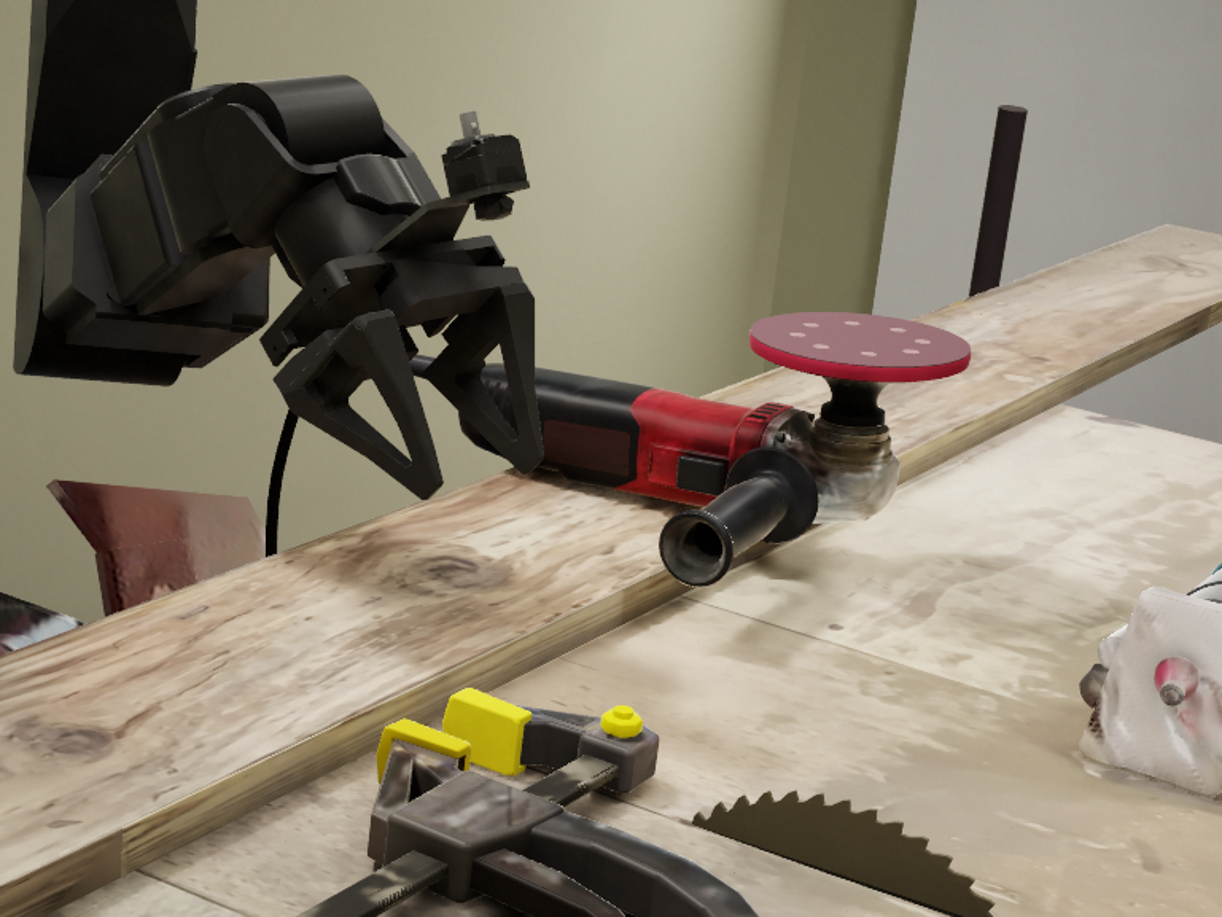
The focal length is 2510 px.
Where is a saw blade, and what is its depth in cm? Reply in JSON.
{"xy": [788, 830], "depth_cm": 98.7}
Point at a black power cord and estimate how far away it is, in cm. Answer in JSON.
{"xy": [287, 427], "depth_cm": 140.7}
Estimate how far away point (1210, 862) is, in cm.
103.0
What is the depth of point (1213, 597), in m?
1.12
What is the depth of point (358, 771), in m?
1.02
